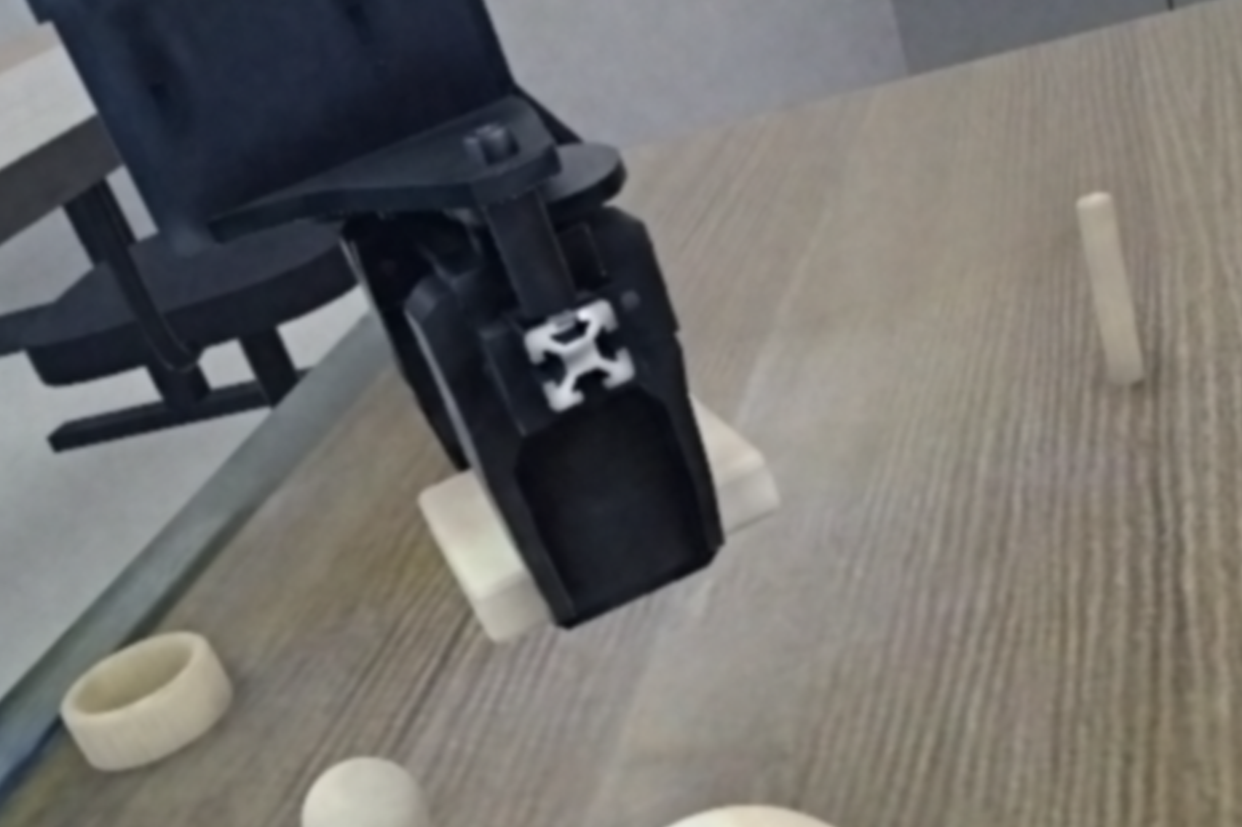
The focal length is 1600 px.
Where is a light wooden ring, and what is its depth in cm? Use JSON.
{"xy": [175, 689], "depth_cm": 40.4}
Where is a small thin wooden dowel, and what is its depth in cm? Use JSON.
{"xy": [1112, 268], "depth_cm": 40.9}
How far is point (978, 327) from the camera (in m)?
0.487
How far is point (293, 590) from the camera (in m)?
0.472
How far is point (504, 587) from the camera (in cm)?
21.4
